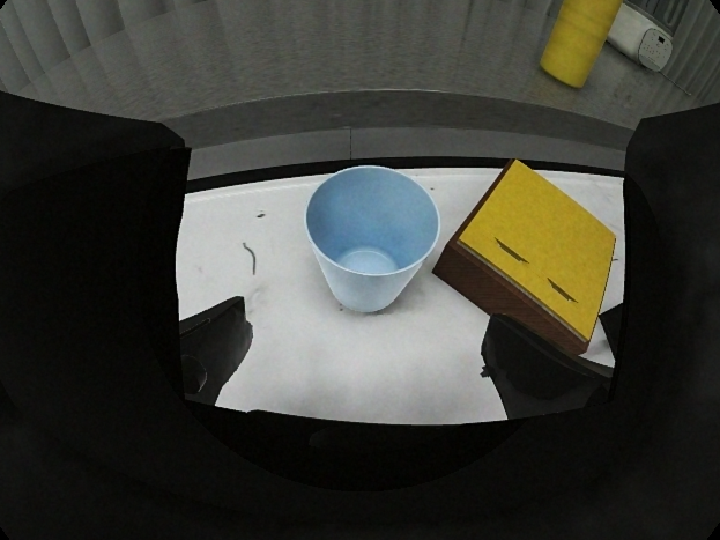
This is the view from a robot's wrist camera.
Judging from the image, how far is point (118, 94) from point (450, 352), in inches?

16.8

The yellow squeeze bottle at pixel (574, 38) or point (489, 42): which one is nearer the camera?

yellow squeeze bottle at pixel (574, 38)

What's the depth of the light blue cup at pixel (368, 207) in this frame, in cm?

20.8

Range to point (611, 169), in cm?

33.3

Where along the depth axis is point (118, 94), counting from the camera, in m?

0.225

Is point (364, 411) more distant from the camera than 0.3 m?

No.

